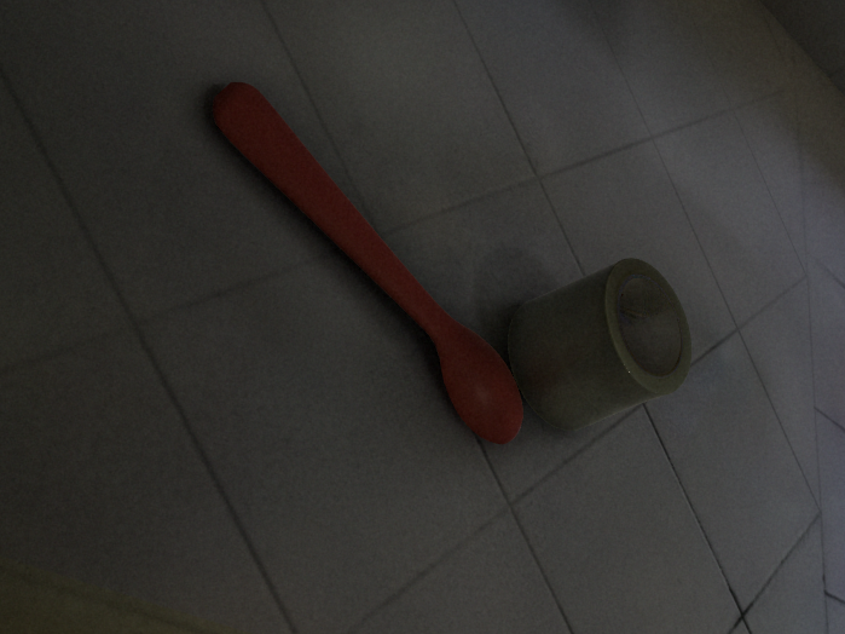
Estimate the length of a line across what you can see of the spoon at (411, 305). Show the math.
Actual size: about 15.5 cm
Endpoints: (227, 84), (518, 432)
Size in the image = sqrt((518 - 227)^2 + (432 - 84)^2) = 454 px
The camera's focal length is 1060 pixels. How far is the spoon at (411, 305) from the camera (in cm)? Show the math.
Depth = focal length * actual size / size in the image = 1060 * 15.5 / 454 = 36.2 cm
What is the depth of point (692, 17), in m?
0.618
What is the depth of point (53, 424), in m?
0.274
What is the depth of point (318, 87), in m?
0.379
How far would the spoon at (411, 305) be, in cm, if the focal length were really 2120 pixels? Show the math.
Depth = focal length * actual size / size in the image = 2120 * 15.5 / 454 = 72.4 cm
